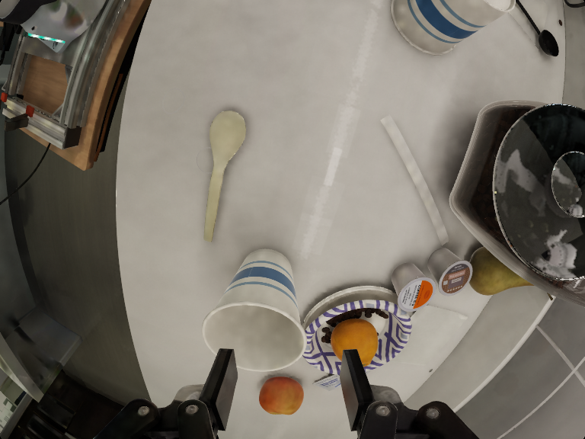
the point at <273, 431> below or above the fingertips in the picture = Below
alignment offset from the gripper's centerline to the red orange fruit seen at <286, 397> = 7 mm to the left, 241 mm down
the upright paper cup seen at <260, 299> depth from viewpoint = 184 mm
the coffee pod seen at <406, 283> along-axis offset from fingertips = 136 mm
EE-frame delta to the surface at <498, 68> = 259 mm to the right, 245 mm up, 123 mm forward
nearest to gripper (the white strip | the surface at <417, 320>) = The white strip
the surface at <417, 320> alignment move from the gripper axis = 192 mm to the right, 113 mm down
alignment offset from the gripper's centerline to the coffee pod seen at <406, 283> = 129 mm to the right, 20 mm down
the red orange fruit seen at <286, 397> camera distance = 329 mm
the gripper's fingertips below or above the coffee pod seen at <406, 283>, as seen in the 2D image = Below
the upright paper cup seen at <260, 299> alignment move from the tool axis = 22 mm to the left, 1 mm up
